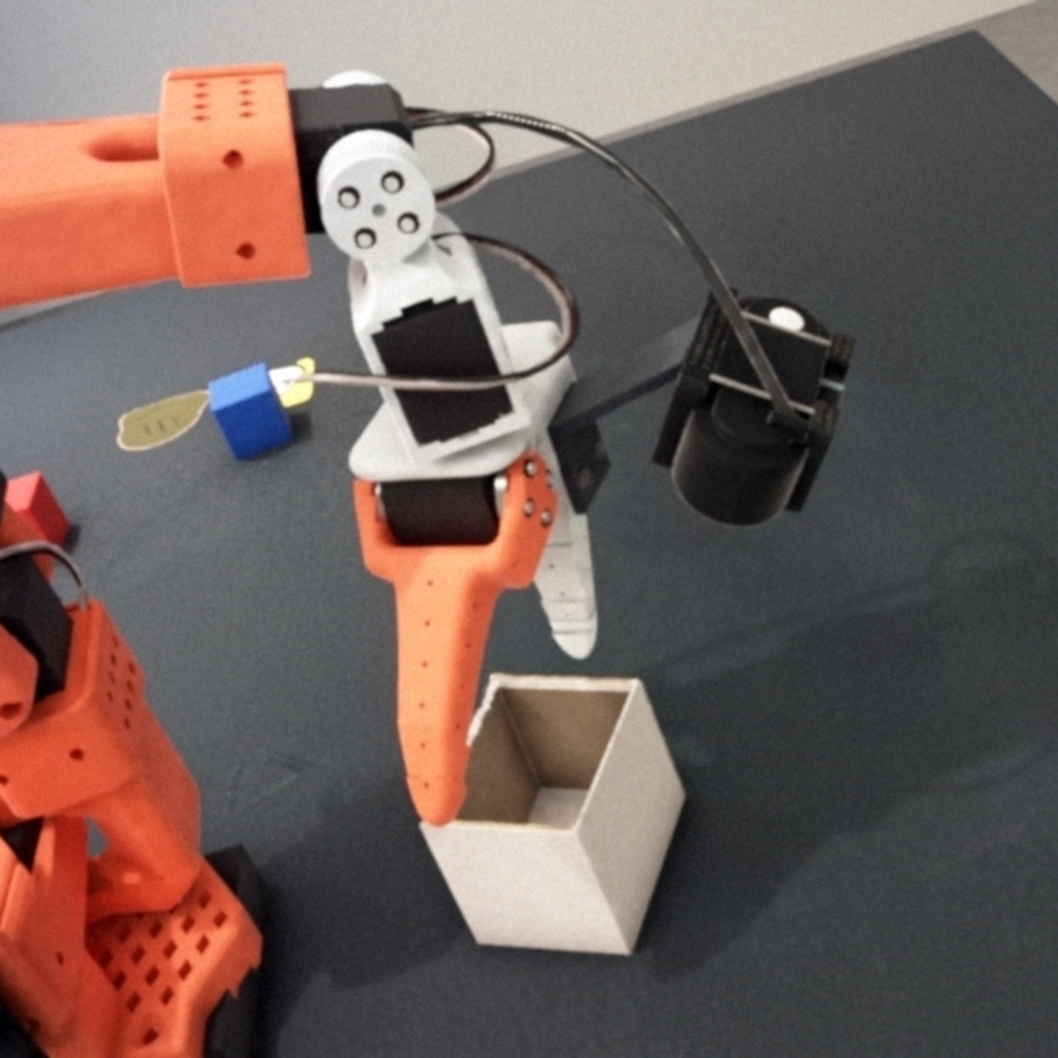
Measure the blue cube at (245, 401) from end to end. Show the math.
True size ≈ 4.0 cm
Opposite edges: (235, 373), (264, 450)
Size in pixels = sqrt((264 - 235)^2 + (450 - 373)^2) = 82 px
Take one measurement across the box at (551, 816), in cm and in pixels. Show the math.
True size ≈ 7.7 cm
Opposite edges: (542, 947), (562, 677)
Size in pixels = sqrt((562 - 542)^2 + (947 - 677)^2) = 271 px
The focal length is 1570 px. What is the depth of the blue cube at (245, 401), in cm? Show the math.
Depth = focal length * true size / size in pixels = 1570 * 4.0 / 82 = 76.6 cm
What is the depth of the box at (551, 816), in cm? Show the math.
Depth = focal length * true size / size in pixels = 1570 * 7.7 / 271 = 44.6 cm
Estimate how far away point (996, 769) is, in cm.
45.9
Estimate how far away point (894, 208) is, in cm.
76.6
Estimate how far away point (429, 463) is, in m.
0.383
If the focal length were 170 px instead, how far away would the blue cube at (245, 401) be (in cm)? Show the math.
Depth = focal length * true size / size in pixels = 170 * 4.0 / 82 = 8.3 cm
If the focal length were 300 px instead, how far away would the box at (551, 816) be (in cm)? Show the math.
Depth = focal length * true size / size in pixels = 300 * 7.7 / 271 = 8.5 cm
